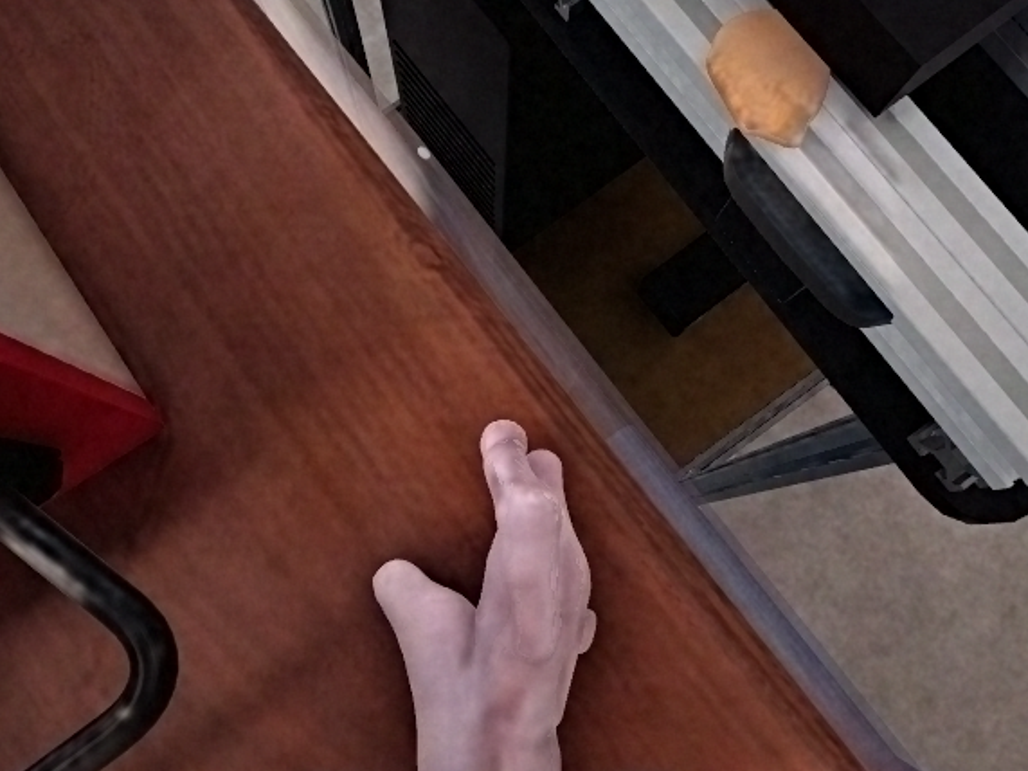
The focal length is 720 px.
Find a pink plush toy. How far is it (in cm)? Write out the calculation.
Pixel: (524, 620)
Edge pixels: (401, 651), (590, 610)
Size in the image = √((590 − 401)² + (651 − 610)²) = 193 px
True size ≈ 4.1 cm
Depth = focal length × true size / size in the image = 720 × 4.1 / 193 = 15.3 cm
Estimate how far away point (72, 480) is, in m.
0.168
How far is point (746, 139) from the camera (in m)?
0.185
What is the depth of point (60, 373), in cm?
13.4
